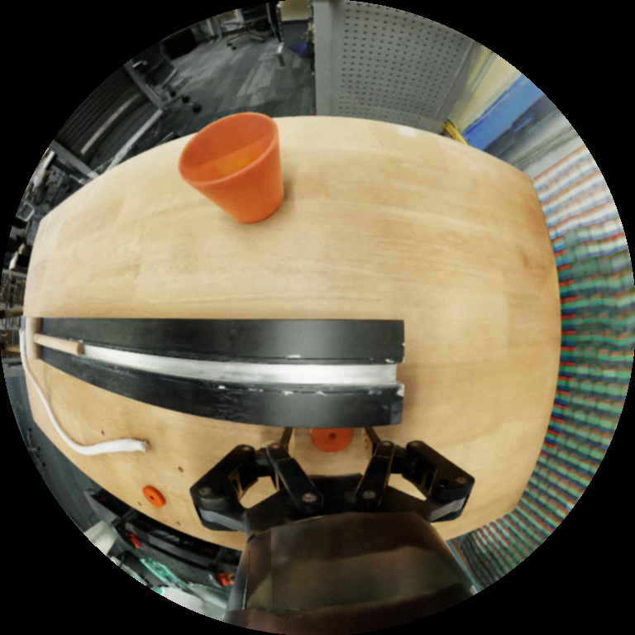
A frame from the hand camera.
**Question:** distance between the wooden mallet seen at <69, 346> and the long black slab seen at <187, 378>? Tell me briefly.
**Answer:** Around 18.2 cm.

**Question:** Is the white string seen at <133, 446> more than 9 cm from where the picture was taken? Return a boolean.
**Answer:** true

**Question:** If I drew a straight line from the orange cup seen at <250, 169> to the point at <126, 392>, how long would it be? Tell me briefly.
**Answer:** Roughly 19.5 cm.

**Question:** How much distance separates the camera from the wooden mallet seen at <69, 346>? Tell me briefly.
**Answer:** 12.7 cm or so.

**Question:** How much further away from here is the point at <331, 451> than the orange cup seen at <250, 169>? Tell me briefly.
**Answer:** 6.1 cm farther.

